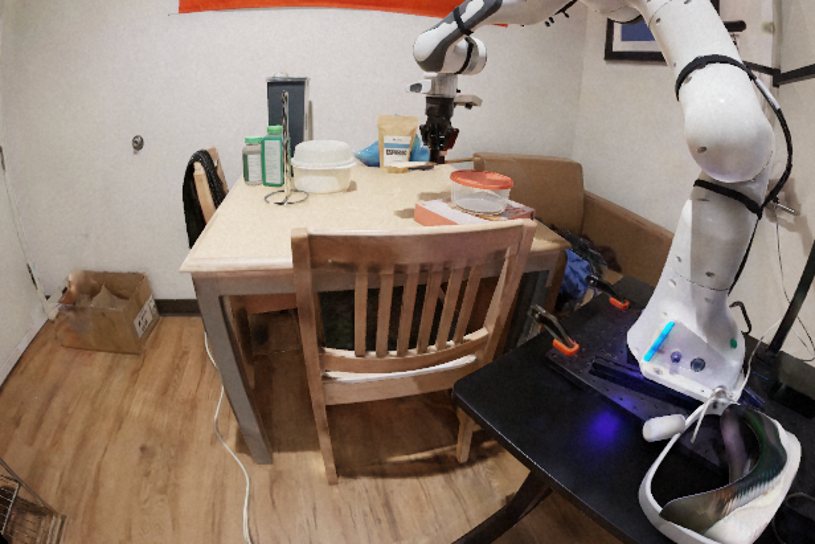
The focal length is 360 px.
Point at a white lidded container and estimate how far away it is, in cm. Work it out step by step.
Position in the image: (335, 176)
Endpoints: (294, 180), (350, 177)
Apparent span = √((350 - 294)² + (180 - 177)²) = 56 px
Actual span ≈ 17.8 cm
Depth = focal length × actual span / apparent span = 360 × 17.8 / 56 = 114.4 cm
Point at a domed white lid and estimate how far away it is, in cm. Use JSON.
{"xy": [326, 159], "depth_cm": 102.6}
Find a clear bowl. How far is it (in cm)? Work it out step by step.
Position in the image: (491, 201)
Endpoints: (451, 196), (506, 202)
Apparent span = √((506 - 451)² + (202 - 196)²) = 55 px
Actual span ≈ 13.5 cm
Depth = focal length × actual span / apparent span = 360 × 13.5 / 55 = 88.4 cm
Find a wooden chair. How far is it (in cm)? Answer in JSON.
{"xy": [401, 324], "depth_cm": 69.3}
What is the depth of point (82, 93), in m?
1.037
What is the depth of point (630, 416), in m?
0.369
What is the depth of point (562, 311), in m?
1.101
